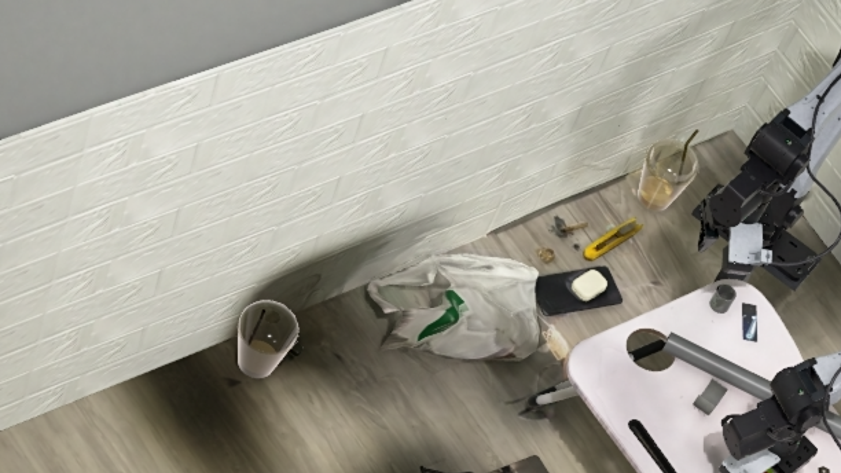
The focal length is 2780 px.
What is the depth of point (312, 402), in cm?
442.8
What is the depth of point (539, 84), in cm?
434.5
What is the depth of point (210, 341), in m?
4.410
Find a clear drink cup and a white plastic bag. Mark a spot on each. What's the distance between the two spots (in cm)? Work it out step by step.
Clear drink cup: pixel (267, 344), depth ≈ 431.9 cm
White plastic bag: pixel (505, 318), depth ≈ 453.4 cm
Offset across the image ≈ 37.0 cm
Depth offset = 453.4 − 431.9 = 21.5 cm
Distance = √(offset across the image² + depth offset²) = √(37.0² + 21.5²) = 42.8 cm
